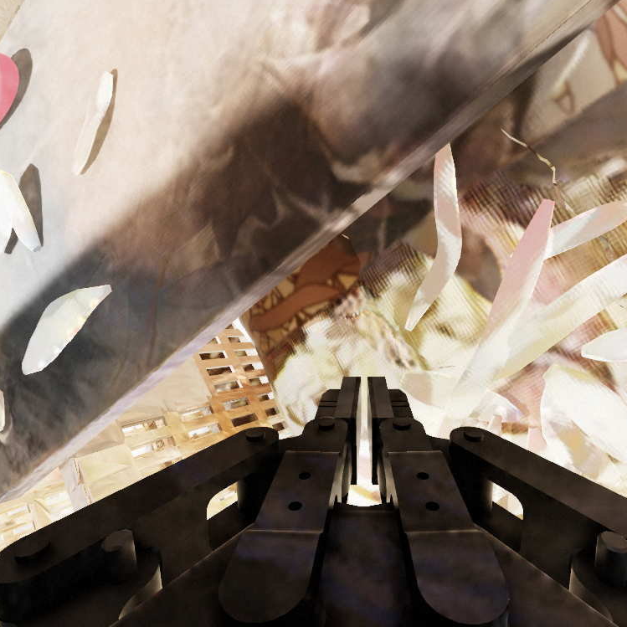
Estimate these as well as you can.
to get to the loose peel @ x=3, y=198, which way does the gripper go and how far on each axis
18.3 cm left, then 8.0 cm up, then 6.9 cm forward
